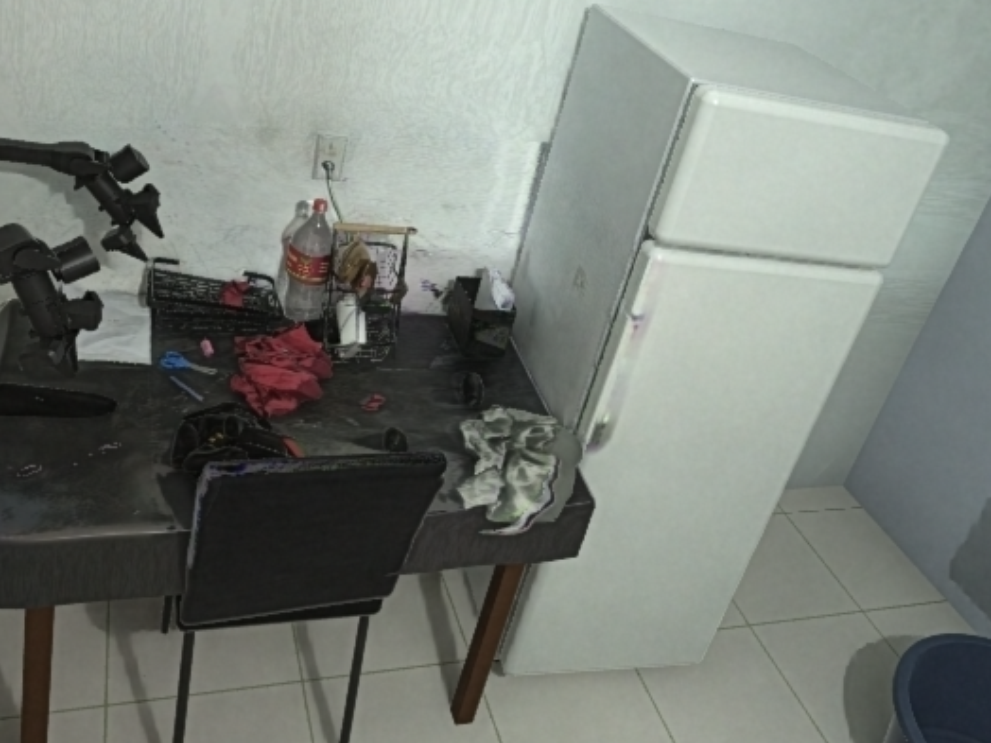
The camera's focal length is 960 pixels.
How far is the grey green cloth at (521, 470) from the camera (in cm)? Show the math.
Real size ≈ 22.3 cm
Opposite edges: (474, 468), (574, 474)
Apparent size = √((574 - 474)² + (474 - 468)²) = 100 px
Depth = focal length · real size / apparent size = 960 · 22.3 / 100 = 214.1 cm
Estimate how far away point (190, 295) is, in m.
2.35
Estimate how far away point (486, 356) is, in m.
2.54
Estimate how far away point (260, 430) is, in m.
1.96
